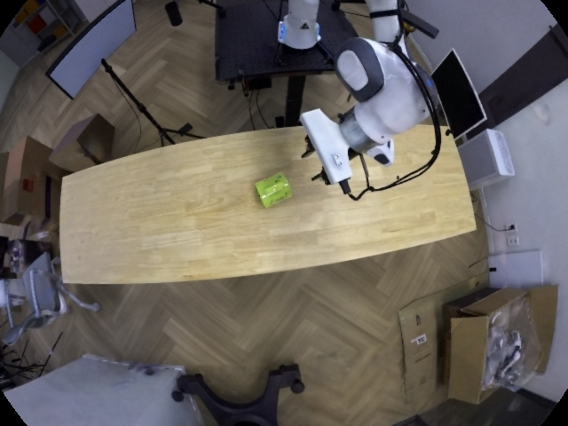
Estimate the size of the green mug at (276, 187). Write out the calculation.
Physical size ≈ 9.7 cm
Edges: (259, 196), (288, 182)
Size in pixels = √((288 − 259)² + (196 − 182)²) = 32 px
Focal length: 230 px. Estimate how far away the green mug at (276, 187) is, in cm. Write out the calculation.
Distance = focal length × physical size / size in pixels = 230 × 9.7 / 32 = 69.7 cm
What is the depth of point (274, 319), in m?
1.35
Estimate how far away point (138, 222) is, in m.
0.74
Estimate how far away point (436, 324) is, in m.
1.36
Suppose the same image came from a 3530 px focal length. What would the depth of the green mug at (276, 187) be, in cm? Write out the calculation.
Distance = focal length × physical size / size in pixels = 3530 × 9.7 / 32 = 1070.0 cm
